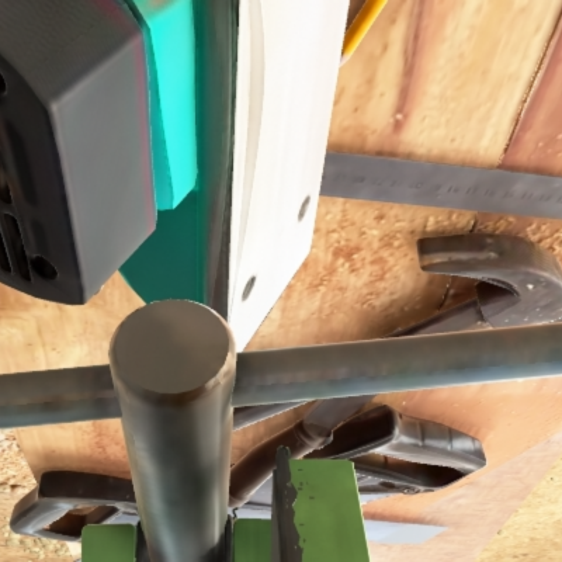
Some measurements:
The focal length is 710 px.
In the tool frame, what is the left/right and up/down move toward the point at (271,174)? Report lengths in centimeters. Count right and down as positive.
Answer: +3.2, +1.1
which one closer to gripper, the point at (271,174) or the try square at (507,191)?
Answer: point at (271,174)
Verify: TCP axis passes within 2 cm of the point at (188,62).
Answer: Nope.
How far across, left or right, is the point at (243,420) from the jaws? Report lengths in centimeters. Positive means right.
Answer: +3.5
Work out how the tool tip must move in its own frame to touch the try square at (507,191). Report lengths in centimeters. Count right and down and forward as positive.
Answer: +16.7, +7.3, +28.6
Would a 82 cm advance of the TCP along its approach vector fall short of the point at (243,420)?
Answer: Nope.
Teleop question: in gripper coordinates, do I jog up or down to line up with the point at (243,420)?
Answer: down
